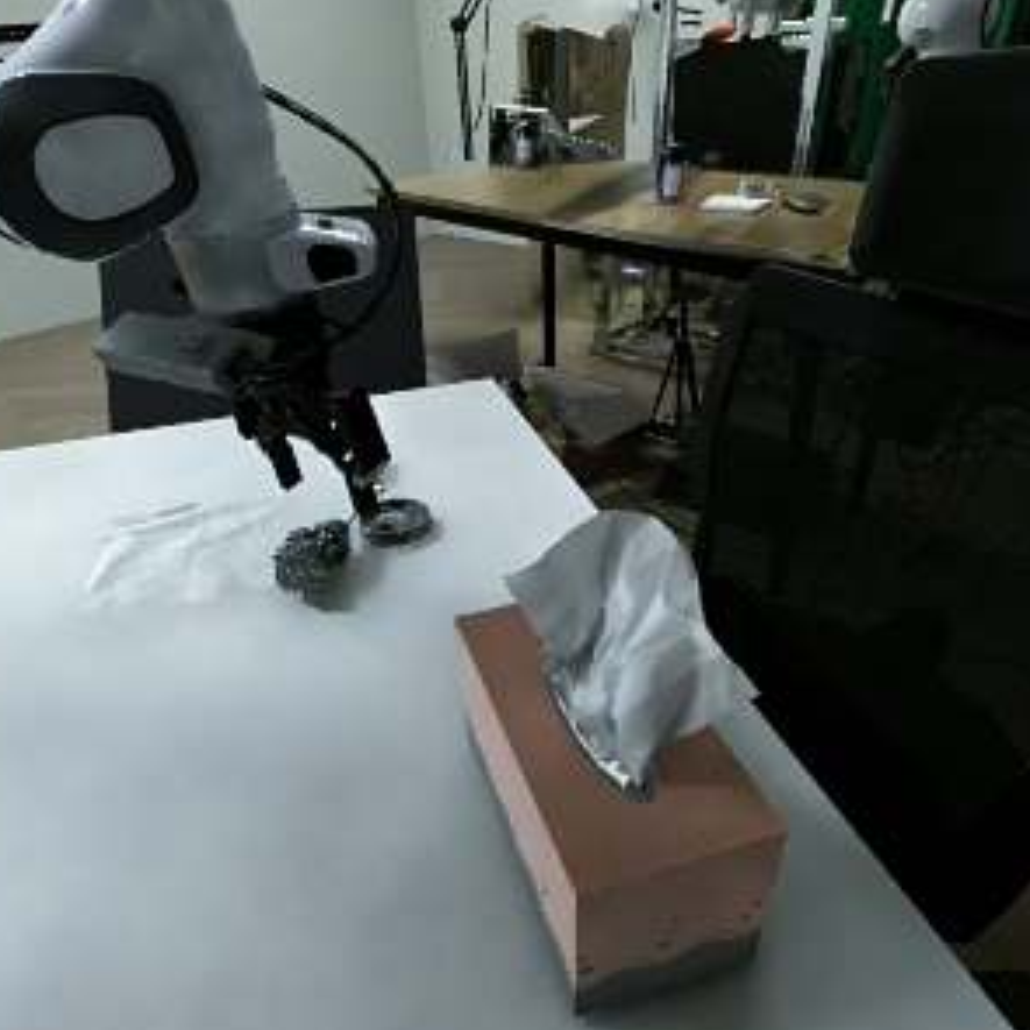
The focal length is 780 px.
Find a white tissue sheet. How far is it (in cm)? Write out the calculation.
Position in the image: (197, 577)
Opposite edges: (94, 569), (271, 539)
Apparent size = √((271 - 94)² + (569 - 539)²) = 180 px
Real size ≈ 18.7 cm
Depth = focal length × real size / apparent size = 780 × 18.7 / 180 = 81.0 cm
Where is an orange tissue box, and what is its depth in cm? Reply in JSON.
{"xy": [658, 920], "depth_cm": 40.9}
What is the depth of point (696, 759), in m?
0.435
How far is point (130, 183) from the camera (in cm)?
42.9
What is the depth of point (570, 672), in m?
0.488
